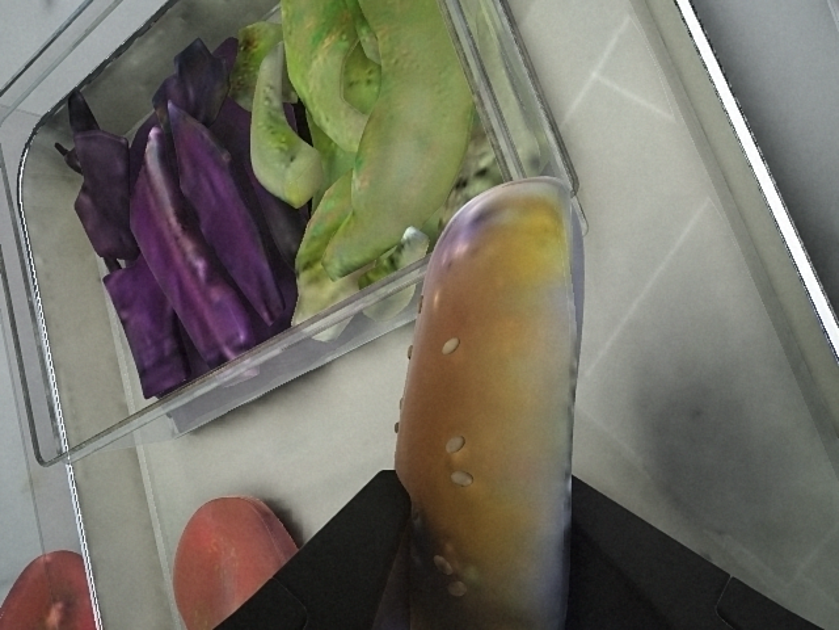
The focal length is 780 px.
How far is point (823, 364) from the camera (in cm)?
16.4
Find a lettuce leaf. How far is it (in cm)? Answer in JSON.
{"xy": [279, 172], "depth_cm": 23.9}
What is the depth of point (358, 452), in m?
0.25
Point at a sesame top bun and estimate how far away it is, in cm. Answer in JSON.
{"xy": [477, 523], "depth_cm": 8.4}
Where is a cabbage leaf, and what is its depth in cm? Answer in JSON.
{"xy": [130, 299], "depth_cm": 27.7}
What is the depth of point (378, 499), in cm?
9.2
